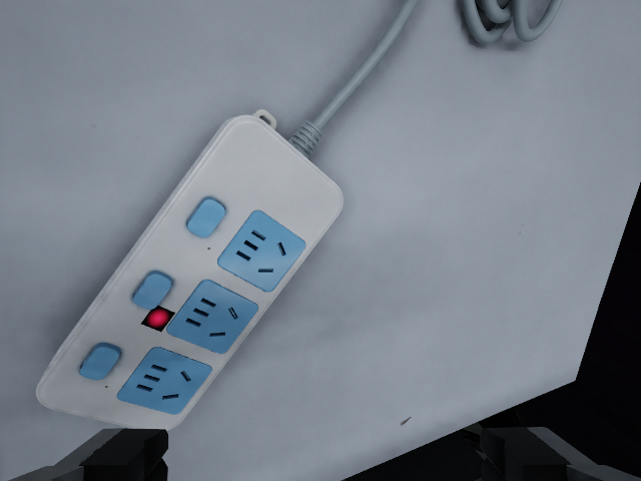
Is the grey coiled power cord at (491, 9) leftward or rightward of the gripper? right
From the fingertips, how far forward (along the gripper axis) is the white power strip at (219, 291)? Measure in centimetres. about 8 centimeters
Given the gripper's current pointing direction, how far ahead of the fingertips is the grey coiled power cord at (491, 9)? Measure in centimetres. about 9 centimeters
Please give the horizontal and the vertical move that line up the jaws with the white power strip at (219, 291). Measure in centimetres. 5 centimeters to the left and 3 centimeters up
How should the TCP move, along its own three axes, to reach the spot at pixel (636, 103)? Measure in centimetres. 27 centimeters to the right, 19 centimeters up and 18 centimeters forward
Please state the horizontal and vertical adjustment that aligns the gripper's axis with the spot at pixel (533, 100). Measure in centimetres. 15 centimeters to the right and 17 centimeters up
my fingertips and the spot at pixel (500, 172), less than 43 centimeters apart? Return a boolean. true
